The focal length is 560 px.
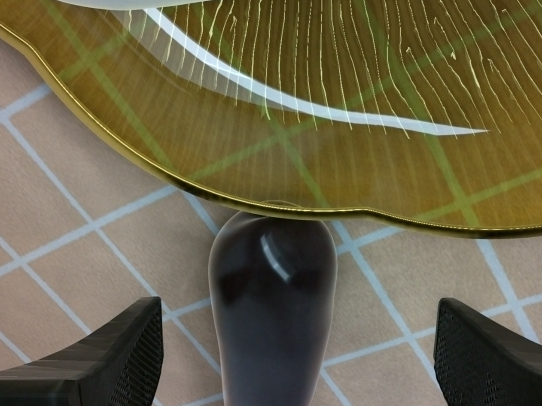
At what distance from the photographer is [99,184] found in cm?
19.5

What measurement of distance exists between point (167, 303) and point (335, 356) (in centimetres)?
7.0

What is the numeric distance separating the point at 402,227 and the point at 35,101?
12.2 cm

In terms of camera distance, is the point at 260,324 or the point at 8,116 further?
the point at 8,116

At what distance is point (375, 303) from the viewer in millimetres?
208

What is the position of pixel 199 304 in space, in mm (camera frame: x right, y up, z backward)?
(-28, -40, -219)

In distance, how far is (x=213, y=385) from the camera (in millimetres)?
244

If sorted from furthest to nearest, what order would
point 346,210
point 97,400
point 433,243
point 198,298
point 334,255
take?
point 198,298
point 433,243
point 334,255
point 346,210
point 97,400

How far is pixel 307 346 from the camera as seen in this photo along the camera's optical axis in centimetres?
17.4

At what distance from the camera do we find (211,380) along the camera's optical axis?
0.242m

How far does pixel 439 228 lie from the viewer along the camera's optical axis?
141mm

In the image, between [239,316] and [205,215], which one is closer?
[239,316]

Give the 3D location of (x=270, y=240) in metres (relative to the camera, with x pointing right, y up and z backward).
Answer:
(0.000, -0.010, -0.153)

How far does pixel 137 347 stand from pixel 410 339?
115mm

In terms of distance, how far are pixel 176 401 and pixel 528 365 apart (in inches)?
6.96

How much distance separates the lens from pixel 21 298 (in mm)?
230

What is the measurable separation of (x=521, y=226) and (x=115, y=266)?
0.475ft

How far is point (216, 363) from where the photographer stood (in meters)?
0.236

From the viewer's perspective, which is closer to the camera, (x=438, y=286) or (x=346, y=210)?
(x=346, y=210)

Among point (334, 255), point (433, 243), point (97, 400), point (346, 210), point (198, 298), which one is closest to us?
point (97, 400)

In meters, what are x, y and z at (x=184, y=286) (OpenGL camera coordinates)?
(-0.033, -0.032, -0.215)

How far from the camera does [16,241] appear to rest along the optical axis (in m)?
0.214
